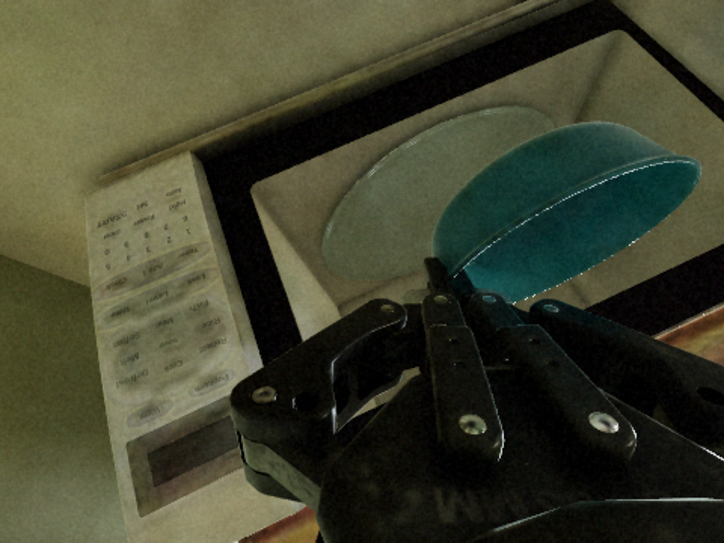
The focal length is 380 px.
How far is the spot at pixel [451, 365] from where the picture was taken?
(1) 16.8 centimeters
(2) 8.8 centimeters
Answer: (2) 8.8 centimeters
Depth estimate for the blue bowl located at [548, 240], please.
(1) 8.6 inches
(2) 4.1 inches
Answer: (1) 8.6 inches
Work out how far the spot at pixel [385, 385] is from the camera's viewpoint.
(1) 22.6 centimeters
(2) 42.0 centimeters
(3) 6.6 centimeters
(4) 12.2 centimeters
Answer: (4) 12.2 centimeters
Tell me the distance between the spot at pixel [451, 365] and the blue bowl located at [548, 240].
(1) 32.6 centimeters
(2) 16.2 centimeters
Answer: (2) 16.2 centimeters
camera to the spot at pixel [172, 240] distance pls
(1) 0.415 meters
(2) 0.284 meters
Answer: (2) 0.284 meters
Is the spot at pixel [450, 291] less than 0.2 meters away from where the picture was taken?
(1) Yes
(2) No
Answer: (1) Yes
